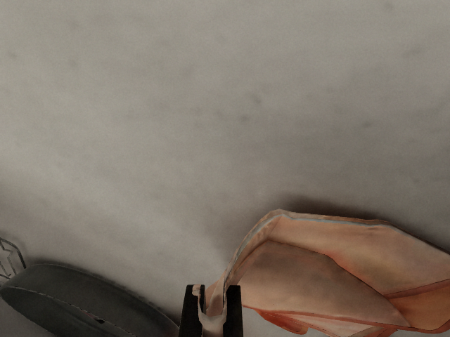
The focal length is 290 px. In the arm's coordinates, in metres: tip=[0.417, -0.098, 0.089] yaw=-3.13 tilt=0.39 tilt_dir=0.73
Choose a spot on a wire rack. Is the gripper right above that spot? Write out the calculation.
Wire rack: pixel (13, 246)
Going straight down, the gripper lands at: (249, 195)
Gap right in the picture ~ -0.240 m
Gap up in the picture ~ -0.151 m
Picture right, in the arm's axes = (cos(yaw), sin(yaw)) = (cos(-3.13), sin(-3.13)) = (-1.000, -0.012)
Picture up, in the arm's axes = (-sin(yaw), cos(yaw)) = (0.012, -1.000)
Move = gap right * picture right + gap up * picture up = -0.240 * (-1.000, -0.012) + (-0.151) * (0.012, -1.000) = (0.238, 0.154) m
Goal = tip + move = (0.417, -0.098) + (0.238, 0.154) = (0.655, 0.056) m
Distance to move = sqrt(0.238**2 + 0.154**2) = 0.283 m
Lined up (within 0.02 m)? 0.283 >= 0.02, so no
